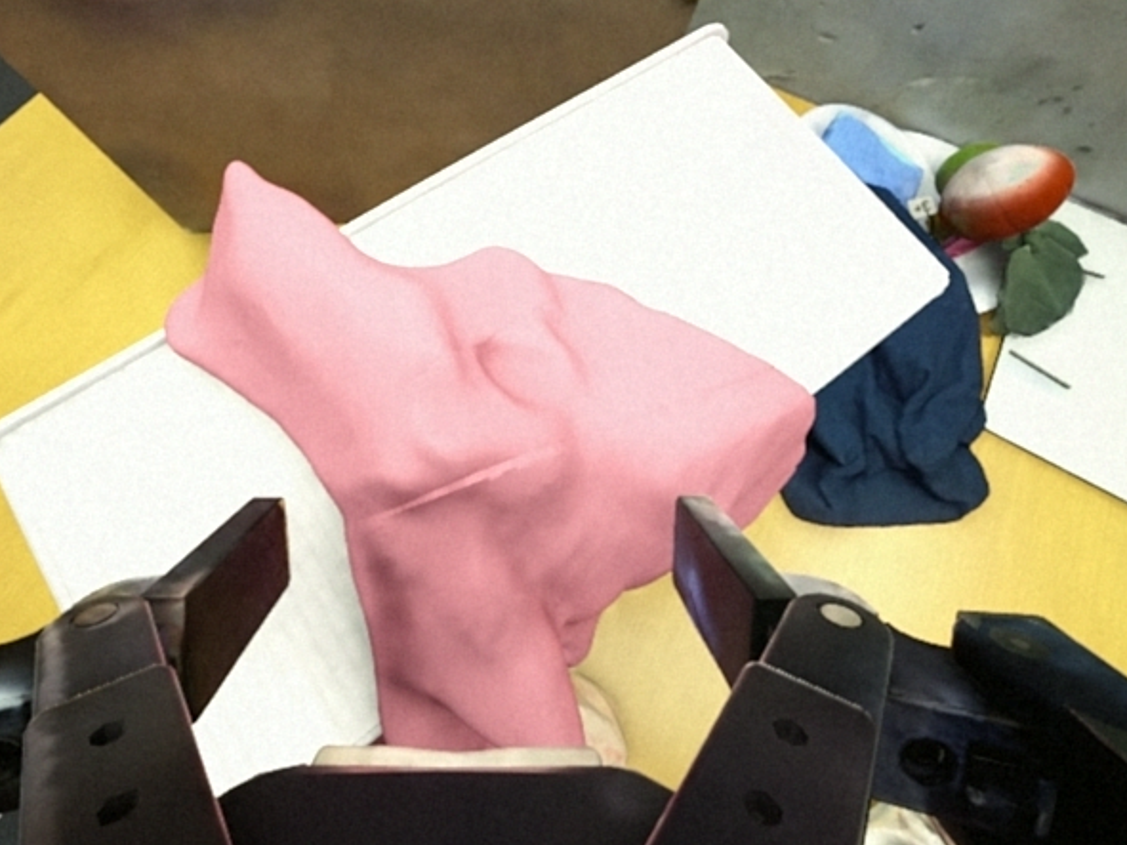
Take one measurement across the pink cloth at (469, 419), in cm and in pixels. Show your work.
True span ~ 13.5 cm
Endpoints: (371, 654), (535, 263)
Span in the image = sqrt((535 - 371)**2 + (654 - 263)**2) = 424 px
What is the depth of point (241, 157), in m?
0.444
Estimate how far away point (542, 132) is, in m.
0.230
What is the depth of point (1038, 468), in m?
0.461
